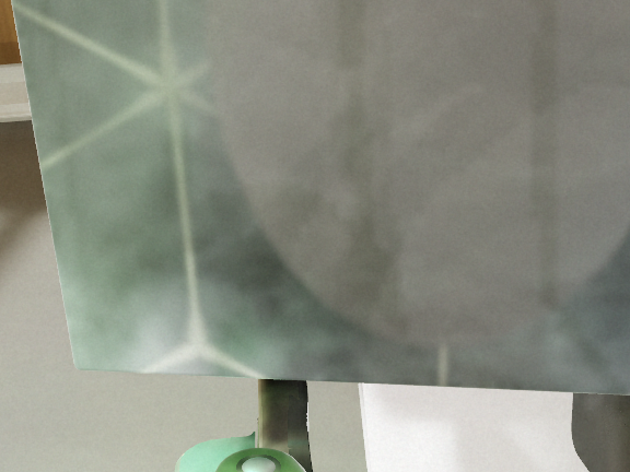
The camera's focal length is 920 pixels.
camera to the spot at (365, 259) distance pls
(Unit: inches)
5.1 inches

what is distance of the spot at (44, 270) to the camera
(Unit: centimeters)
65.6 centimeters

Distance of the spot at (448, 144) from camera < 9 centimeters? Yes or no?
No

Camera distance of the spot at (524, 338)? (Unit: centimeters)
13.3 centimeters

